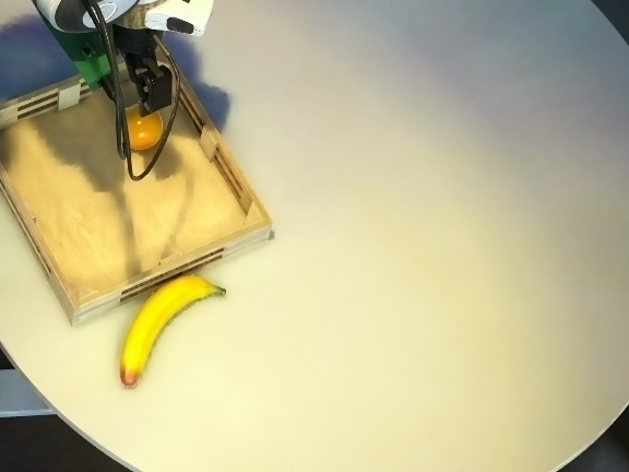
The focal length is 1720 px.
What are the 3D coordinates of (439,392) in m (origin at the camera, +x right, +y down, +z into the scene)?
(0.157, 0.197, 2.170)

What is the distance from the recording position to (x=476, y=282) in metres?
2.254

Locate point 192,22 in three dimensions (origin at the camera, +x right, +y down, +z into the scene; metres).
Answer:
(-0.133, -0.234, 1.887)

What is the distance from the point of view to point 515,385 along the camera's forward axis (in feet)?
7.198

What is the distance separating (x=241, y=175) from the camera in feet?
7.235

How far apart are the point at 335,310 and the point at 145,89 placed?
398 mm

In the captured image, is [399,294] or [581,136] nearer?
[399,294]

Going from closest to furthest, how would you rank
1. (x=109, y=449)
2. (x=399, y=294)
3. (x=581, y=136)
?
(x=109, y=449)
(x=399, y=294)
(x=581, y=136)

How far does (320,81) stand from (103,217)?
0.373 meters

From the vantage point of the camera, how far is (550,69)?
7.990ft

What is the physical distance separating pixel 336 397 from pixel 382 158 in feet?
1.168

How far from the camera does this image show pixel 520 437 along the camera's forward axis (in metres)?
2.161

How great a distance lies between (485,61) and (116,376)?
0.712 m

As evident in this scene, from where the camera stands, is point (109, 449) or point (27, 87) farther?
point (27, 87)

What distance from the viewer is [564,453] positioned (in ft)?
7.089

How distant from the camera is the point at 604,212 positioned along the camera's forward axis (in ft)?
7.673

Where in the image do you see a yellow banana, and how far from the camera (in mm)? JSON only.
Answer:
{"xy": [132, 351], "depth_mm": 2088}

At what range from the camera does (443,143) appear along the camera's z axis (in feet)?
7.697
